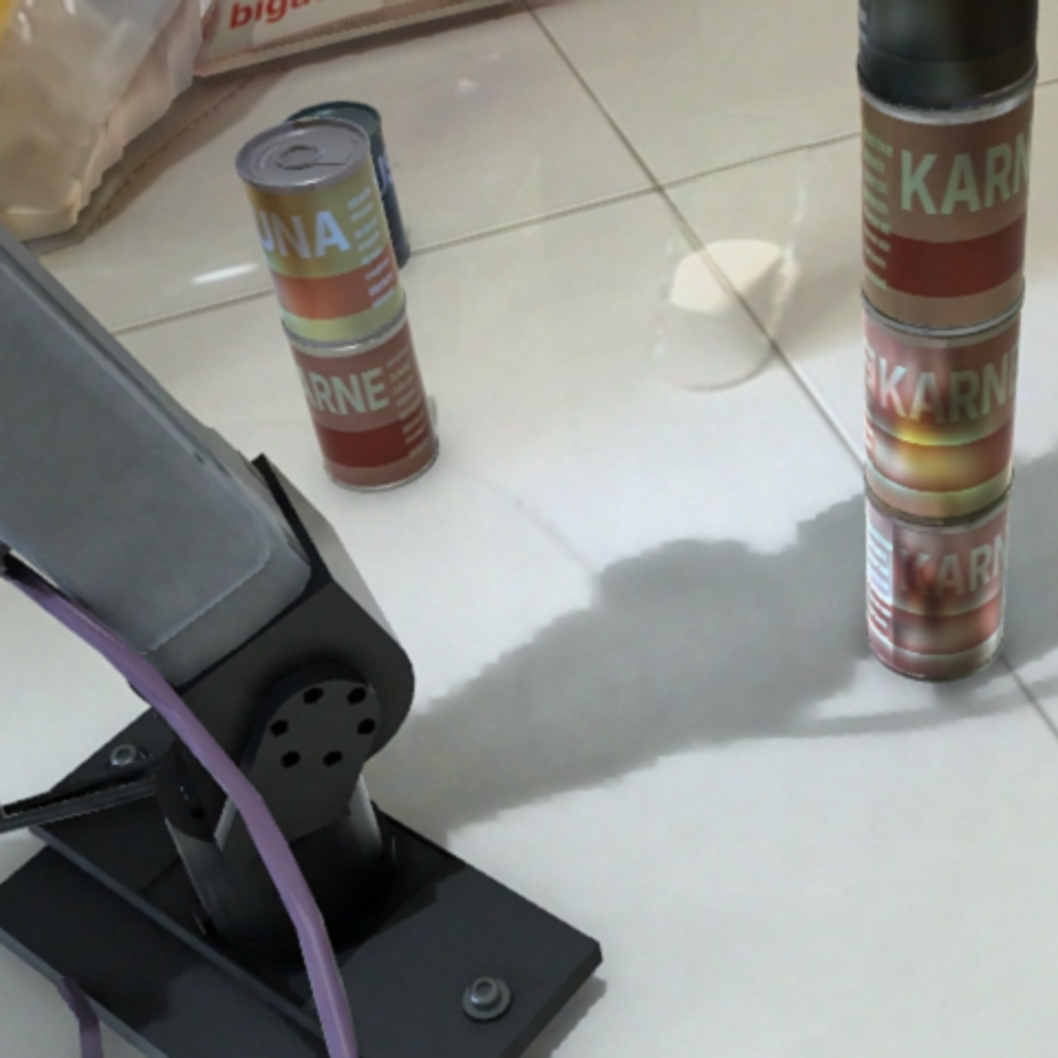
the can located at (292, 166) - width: 0.052 m
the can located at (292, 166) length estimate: 0.094 m
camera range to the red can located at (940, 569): 0.620 m
